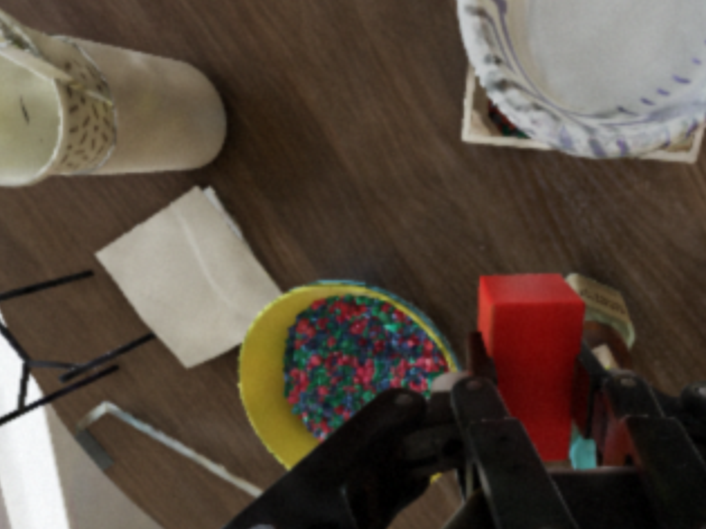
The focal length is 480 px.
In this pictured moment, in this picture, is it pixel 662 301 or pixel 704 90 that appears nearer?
pixel 704 90

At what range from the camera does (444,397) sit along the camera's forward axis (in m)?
0.125

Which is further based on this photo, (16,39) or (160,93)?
(160,93)

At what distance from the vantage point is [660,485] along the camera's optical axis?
0.070m

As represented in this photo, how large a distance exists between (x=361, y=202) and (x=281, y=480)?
0.309 metres

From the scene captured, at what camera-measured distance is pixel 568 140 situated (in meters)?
0.216

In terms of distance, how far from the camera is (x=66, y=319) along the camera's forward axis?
55.4cm

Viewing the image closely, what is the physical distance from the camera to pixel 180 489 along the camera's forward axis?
0.556 meters

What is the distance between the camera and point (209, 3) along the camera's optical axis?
1.325 ft

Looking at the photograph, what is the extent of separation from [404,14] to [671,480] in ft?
1.121

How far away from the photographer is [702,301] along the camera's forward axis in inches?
11.47

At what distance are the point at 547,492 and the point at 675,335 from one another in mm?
308

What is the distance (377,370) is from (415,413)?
0.277m

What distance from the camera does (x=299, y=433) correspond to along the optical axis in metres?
0.399

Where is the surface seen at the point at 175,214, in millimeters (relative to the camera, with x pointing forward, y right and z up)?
(450, -138, 38)

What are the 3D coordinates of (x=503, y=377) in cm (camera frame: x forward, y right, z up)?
(13.9, 4.8, -3.6)

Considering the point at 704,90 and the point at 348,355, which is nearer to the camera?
the point at 704,90
